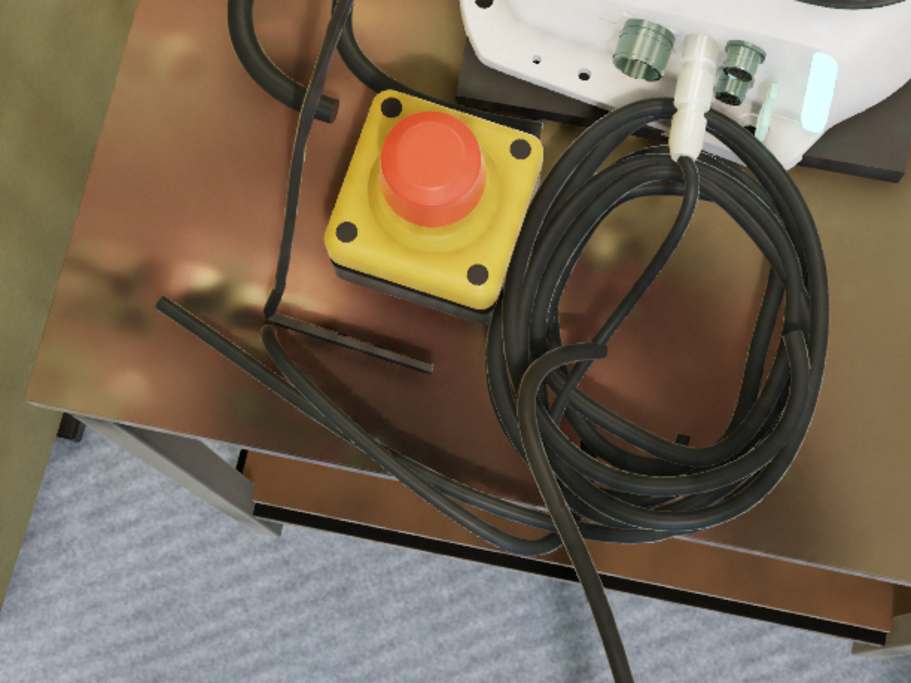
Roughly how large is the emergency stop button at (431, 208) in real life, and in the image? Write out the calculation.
Real size ≈ 8.5 cm
Edges: (401, 299), (463, 113)
Apparent size = √((463 - 401)² + (299 - 113)²) = 196 px
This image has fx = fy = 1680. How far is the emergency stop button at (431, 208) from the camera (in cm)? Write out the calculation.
Depth = focal length × real size / apparent size = 1680 × 8.5 / 196 = 72.9 cm
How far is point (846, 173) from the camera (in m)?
0.761
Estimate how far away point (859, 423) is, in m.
0.741
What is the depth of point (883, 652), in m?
1.205
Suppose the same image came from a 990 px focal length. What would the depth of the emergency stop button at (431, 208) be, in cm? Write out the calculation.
Depth = focal length × real size / apparent size = 990 × 8.5 / 196 = 42.9 cm
